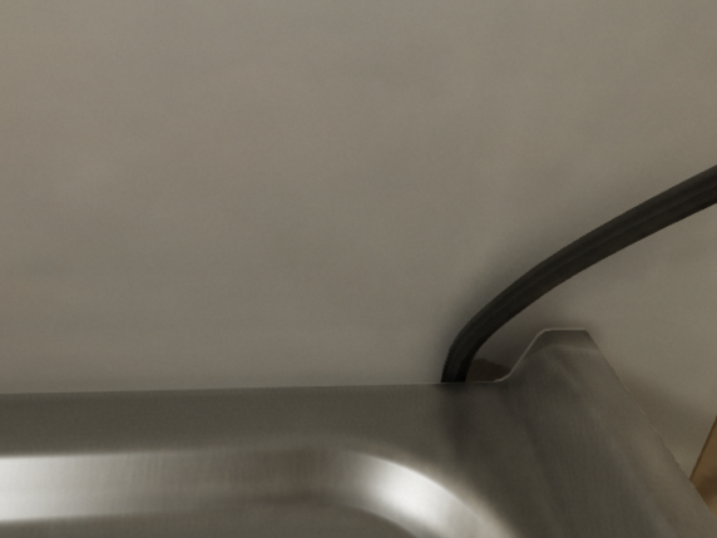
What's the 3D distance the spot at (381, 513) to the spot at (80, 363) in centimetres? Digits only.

9.0

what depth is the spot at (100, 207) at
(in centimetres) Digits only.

17.0

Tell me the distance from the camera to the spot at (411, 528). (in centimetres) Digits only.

16.6

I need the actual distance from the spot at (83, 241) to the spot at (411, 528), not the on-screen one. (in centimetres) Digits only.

10.4

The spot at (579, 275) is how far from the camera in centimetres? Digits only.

20.1

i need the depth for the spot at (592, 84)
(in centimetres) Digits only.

17.0

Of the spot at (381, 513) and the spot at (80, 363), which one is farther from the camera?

spot at (80, 363)

